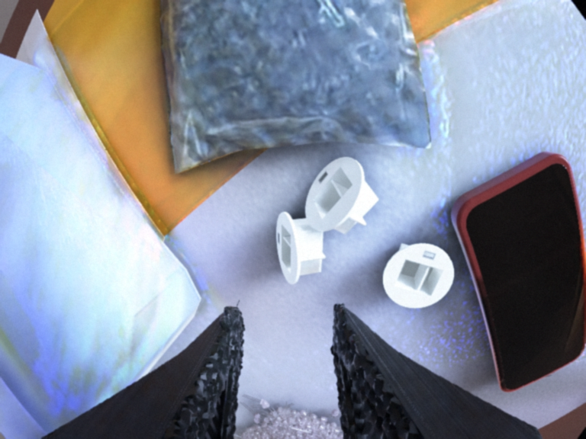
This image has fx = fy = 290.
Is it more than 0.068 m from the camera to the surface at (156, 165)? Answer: Yes
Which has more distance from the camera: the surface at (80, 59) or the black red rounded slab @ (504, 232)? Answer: The surface at (80, 59)
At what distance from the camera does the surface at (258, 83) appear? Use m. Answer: 0.104 m
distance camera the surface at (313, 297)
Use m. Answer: 0.153 m
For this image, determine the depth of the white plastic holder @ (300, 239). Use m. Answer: 0.120 m
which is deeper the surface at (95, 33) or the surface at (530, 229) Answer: The surface at (95, 33)
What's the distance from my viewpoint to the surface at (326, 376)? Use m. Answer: 0.172 m
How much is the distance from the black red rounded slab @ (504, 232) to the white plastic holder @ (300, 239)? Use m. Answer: 0.090 m
